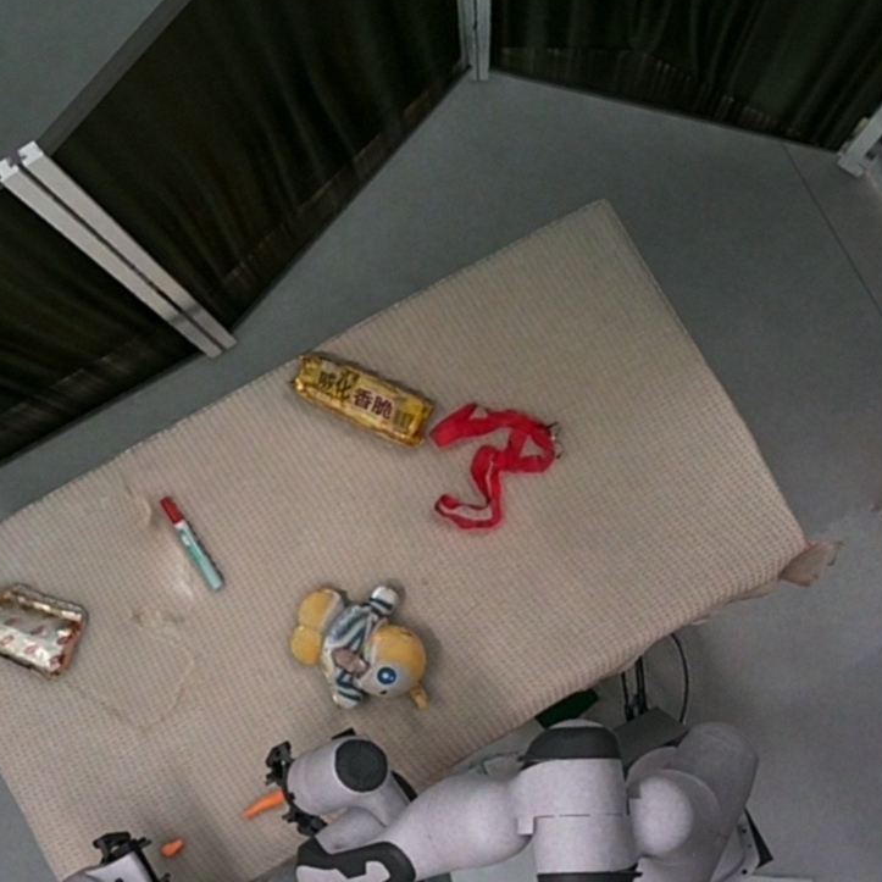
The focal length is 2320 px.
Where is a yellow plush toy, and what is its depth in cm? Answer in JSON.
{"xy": [367, 647], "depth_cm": 325.2}
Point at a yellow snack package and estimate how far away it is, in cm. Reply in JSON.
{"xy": [377, 408], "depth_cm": 333.7}
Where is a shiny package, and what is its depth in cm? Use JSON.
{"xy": [11, 627], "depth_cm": 333.0}
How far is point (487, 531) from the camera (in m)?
3.345
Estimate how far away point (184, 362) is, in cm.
403.2
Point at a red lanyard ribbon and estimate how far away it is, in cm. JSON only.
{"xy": [526, 425], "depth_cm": 334.9}
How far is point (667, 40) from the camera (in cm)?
359.3
